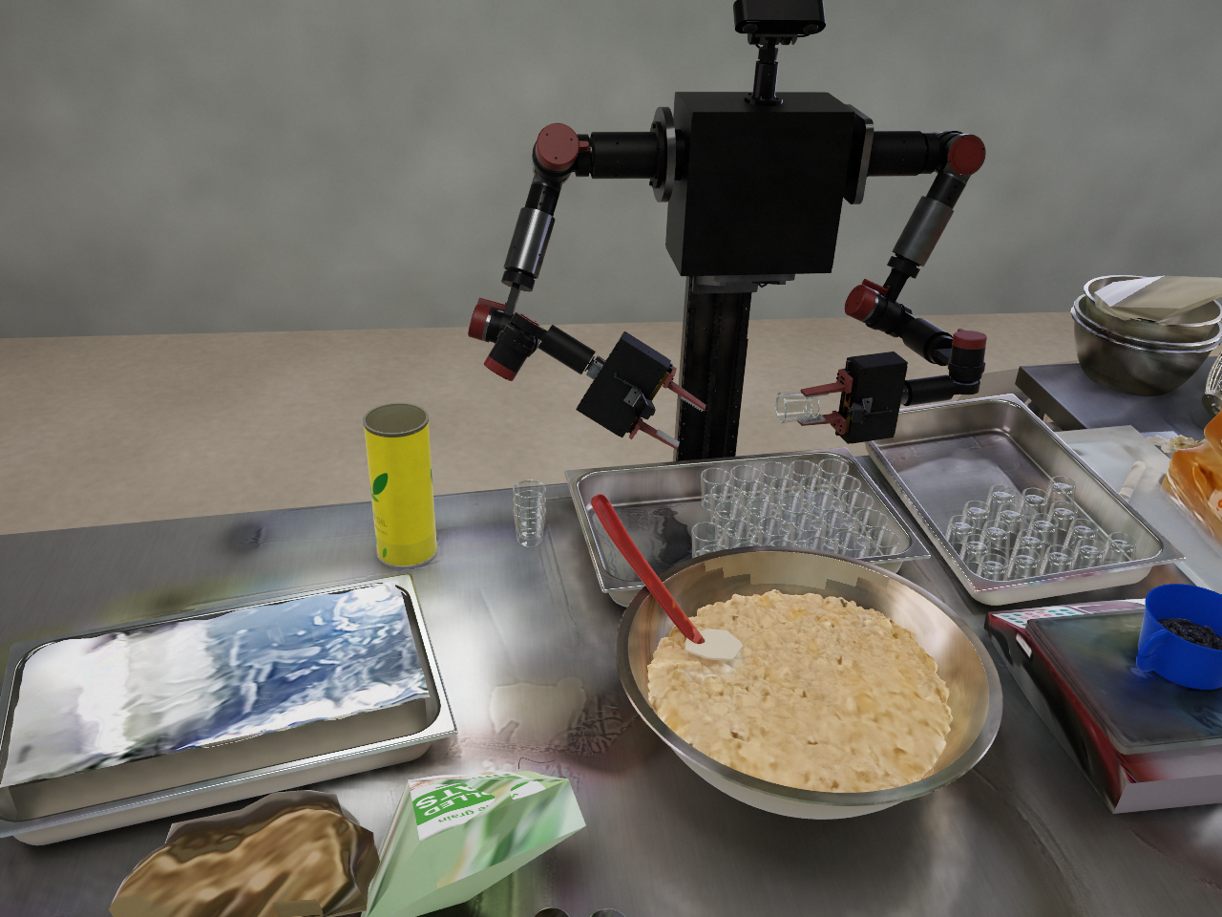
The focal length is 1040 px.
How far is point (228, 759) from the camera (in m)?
1.24
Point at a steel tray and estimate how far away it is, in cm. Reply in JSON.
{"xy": [216, 731], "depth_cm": 124.6}
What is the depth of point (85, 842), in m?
1.17
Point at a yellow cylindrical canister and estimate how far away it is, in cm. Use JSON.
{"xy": [409, 517], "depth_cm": 156.4}
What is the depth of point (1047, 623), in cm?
139.6
